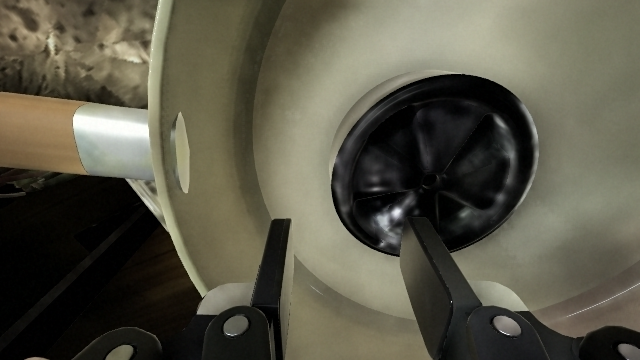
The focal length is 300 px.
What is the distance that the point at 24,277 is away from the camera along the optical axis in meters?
1.350

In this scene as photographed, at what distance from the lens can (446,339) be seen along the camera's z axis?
0.069 meters

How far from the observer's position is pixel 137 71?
13.8 cm

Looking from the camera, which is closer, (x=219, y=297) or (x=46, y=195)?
(x=219, y=297)

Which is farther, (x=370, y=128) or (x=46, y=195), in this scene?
(x=46, y=195)

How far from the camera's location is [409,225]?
9.4 centimetres

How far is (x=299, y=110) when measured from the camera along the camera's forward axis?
14.0 centimetres

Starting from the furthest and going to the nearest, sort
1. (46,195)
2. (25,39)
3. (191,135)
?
(46,195)
(25,39)
(191,135)

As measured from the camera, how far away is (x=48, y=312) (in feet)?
1.831

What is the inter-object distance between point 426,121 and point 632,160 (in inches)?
4.79

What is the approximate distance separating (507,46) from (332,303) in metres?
0.165

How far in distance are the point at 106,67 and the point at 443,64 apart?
0.153 metres

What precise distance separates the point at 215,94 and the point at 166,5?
0.136 ft

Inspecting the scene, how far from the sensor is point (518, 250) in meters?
0.175

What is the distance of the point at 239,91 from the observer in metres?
0.132

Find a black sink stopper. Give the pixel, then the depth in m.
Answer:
[488, 163], 0.127 m

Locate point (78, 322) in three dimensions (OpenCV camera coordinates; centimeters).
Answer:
(-119.9, 70.8, 147.8)

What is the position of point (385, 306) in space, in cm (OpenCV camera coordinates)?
(4.3, 8.3, 19.6)
